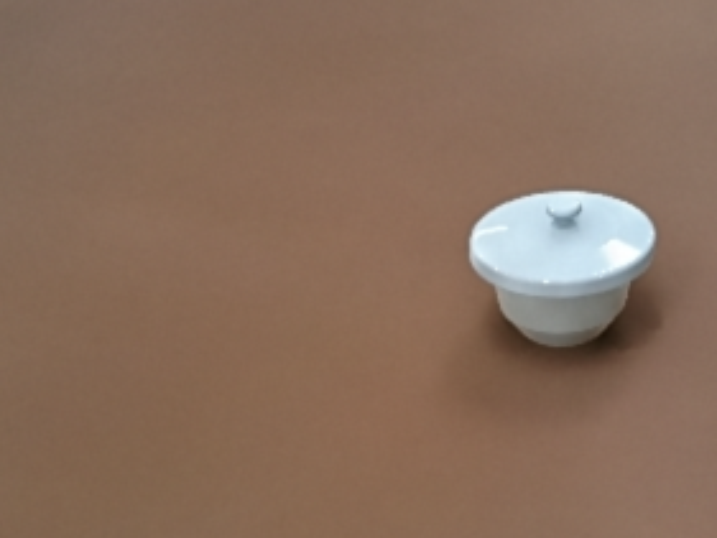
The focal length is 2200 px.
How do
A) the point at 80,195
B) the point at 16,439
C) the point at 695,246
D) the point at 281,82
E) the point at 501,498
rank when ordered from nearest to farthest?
the point at 501,498 → the point at 16,439 → the point at 695,246 → the point at 80,195 → the point at 281,82

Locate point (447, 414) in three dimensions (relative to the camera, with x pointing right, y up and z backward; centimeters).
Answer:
(2.4, -3.8, -58.2)

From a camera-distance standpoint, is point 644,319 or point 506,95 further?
point 506,95

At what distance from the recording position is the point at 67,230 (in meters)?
0.682

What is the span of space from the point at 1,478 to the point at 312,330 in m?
0.103

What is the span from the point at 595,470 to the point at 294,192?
0.583 ft

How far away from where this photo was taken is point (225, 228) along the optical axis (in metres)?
0.678

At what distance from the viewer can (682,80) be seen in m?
0.749

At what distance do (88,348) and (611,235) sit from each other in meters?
0.150

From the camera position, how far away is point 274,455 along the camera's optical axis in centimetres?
57.0

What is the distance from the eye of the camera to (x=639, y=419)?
574 mm

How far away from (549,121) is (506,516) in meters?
0.218

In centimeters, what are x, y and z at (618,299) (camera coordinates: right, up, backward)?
(7.1, -0.8, -59.9)

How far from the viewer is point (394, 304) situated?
2.074 feet

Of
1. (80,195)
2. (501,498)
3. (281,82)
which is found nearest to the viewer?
(501,498)

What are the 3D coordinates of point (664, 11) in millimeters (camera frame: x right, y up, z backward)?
(111, 94, -799)

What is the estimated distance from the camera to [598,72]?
2.487 feet

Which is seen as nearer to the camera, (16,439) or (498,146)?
(16,439)

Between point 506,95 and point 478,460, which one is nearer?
point 478,460

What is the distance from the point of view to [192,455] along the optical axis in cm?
57.3

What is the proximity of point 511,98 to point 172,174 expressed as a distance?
0.393ft

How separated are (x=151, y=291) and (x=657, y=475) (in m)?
0.171

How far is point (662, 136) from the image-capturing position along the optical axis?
71.4cm
